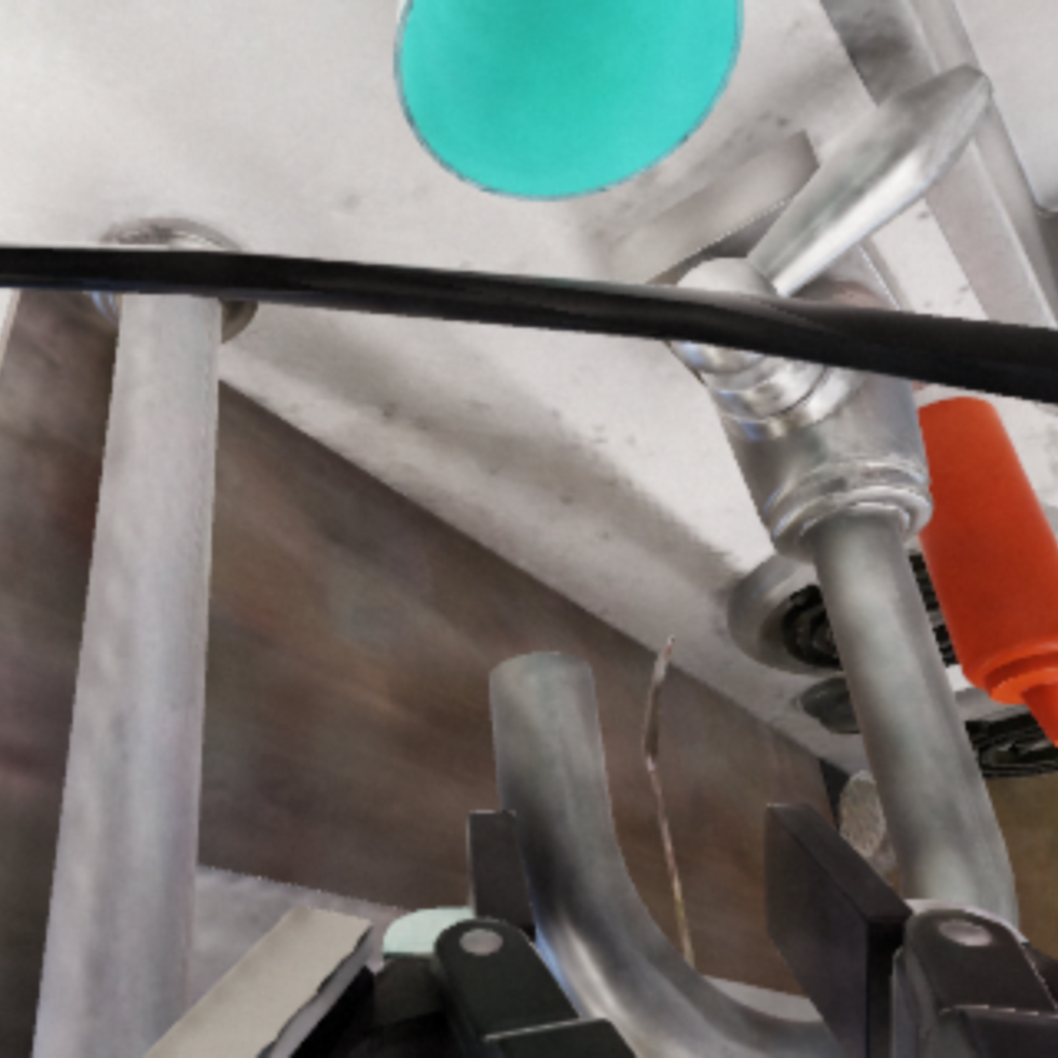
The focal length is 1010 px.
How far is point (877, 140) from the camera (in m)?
0.196
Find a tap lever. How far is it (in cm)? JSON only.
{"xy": [857, 176], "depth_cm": 19.8}
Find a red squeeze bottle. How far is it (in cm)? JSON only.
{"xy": [970, 530], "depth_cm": 28.8}
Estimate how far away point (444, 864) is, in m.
0.293
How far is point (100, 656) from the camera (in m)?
0.192
